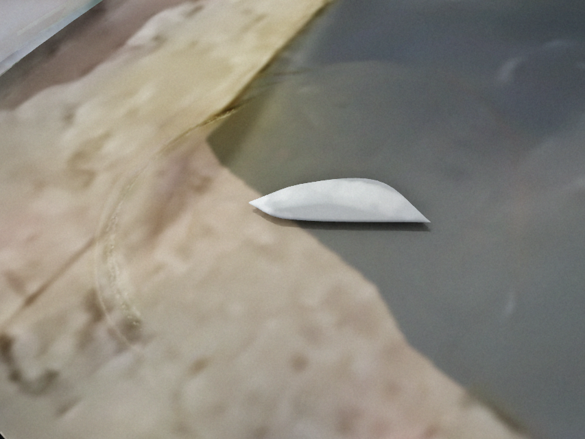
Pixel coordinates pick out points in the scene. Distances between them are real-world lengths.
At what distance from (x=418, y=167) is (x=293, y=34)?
74mm

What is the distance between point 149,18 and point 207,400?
16.1 centimetres

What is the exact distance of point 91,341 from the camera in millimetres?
166

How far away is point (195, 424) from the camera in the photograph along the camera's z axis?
14.2cm

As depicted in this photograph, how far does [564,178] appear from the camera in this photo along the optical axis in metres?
0.140

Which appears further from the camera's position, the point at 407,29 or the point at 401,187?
the point at 407,29

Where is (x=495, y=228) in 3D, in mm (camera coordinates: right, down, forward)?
(48, 2, 140)

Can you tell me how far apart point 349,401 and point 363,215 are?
0.152 feet

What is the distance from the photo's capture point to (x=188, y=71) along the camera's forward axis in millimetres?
212

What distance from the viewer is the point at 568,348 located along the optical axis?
0.398 feet

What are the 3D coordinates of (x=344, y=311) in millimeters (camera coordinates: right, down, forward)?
(13, 22, 144)

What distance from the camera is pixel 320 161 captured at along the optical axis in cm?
17.0

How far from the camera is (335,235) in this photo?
0.155m

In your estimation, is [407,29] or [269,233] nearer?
[269,233]

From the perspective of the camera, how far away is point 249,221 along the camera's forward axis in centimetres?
16.8

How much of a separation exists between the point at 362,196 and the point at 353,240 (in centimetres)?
1.2

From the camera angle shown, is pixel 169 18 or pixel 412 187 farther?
pixel 169 18
